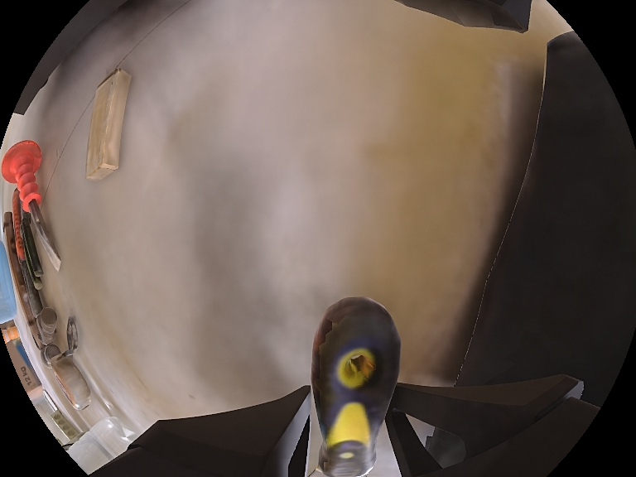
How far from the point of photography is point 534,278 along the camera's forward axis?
0.239 ft

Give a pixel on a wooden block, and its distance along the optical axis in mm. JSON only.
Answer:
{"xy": [98, 171], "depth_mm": 110}

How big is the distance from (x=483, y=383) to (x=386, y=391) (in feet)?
0.196

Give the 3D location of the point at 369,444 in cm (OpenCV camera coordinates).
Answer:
(2.2, 8.7, 6.7)

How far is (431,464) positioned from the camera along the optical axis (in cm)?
4.2

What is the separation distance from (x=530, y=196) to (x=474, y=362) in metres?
0.091

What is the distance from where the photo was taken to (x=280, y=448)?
2.4 cm

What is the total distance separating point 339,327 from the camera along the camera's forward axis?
6.2 centimetres

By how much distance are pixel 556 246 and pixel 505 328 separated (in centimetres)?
4.7

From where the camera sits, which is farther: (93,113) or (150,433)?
(93,113)

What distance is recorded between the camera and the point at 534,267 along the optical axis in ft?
0.244

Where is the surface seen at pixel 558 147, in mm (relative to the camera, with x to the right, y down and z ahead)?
(124, -47, 62)

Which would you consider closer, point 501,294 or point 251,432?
point 251,432

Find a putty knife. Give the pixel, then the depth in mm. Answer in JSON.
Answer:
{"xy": [347, 387], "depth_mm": 63}

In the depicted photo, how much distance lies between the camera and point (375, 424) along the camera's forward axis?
64mm

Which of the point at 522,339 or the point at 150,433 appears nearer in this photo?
the point at 150,433

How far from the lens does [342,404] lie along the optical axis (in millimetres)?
63

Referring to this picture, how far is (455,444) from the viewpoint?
0.214 feet
